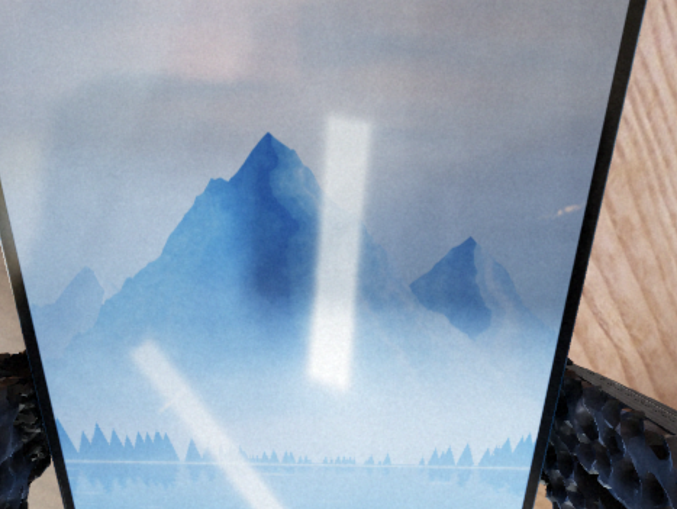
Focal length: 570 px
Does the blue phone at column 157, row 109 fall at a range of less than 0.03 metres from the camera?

no

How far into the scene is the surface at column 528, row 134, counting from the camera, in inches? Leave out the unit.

2.6

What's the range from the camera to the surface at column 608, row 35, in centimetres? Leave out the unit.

6.0

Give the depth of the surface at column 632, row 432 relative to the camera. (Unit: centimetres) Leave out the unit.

7.0

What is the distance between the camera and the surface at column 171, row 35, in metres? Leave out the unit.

0.060

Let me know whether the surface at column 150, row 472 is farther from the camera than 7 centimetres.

yes

